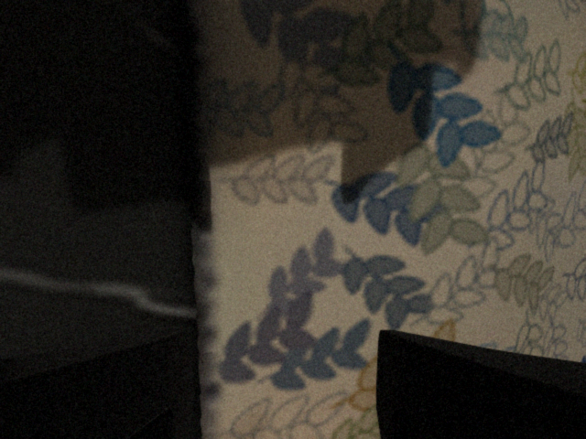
Operator: Does the hand have to go higher or lower in its camera image to point at point x=240, y=79?
Robot: up
Operator: Is point x=581, y=68 less than 0.063 metres away from the gripper tips or not? Answer yes or no.
Robot: no
Operator: Please say distance from gripper finger tip until point x=179, y=294.
Robot: 0.049 metres
Operator: how far left-right is point x=240, y=79 relative to the hand
Robot: 0.010 metres to the left
Operator: What's the approach distance from the fingertips to point x=240, y=79?
Robot: 0.039 metres
